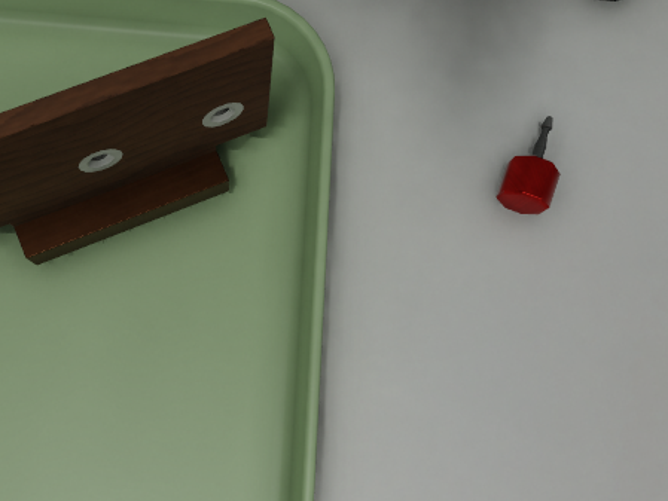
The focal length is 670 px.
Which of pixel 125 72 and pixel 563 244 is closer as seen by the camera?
pixel 125 72

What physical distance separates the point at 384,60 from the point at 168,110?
0.339 ft

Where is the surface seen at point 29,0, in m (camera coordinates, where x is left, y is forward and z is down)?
(0.106, 0.234, -0.086)

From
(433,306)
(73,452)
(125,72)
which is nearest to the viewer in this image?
(125,72)

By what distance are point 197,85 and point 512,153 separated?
0.422 feet

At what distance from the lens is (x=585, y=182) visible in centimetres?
25.8

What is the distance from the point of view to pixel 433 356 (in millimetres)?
235

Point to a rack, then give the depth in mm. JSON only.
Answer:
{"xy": [84, 140], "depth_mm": 176}

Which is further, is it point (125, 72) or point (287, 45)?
point (287, 45)

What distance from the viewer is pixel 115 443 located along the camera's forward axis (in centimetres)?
21.1

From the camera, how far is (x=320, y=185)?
22.4cm

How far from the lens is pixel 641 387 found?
0.796 ft

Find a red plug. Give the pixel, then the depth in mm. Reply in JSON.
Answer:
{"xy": [533, 174], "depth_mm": 236}

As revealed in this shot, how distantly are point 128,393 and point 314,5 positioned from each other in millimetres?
157

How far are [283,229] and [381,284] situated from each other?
0.040m

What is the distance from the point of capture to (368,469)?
8.78 inches

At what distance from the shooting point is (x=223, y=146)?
240mm

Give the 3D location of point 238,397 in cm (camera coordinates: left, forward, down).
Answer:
(3.2, 22.0, 5.0)

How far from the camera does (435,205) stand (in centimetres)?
24.8
